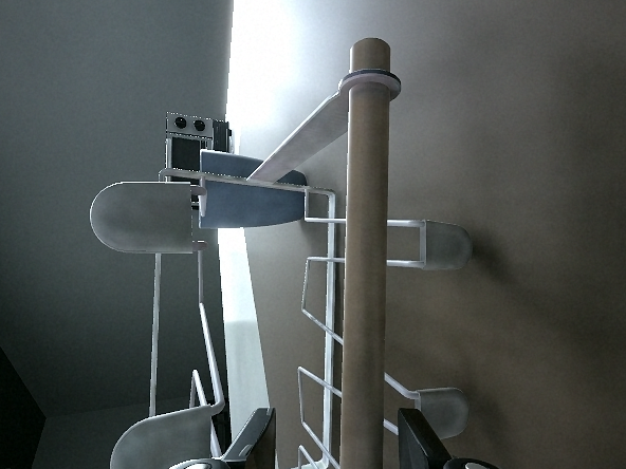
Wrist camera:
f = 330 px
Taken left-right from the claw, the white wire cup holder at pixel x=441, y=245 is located 1.7 inches to the right.
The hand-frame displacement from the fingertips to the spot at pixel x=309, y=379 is 1.1 inches to the left, 1.6 inches down and 9.8 inches forward.
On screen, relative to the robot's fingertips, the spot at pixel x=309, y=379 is higher.
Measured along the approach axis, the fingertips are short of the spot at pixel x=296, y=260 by 10.9 inches.
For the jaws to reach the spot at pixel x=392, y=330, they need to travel 1.3 inches to the right, 0.9 inches up and 3.8 inches forward.
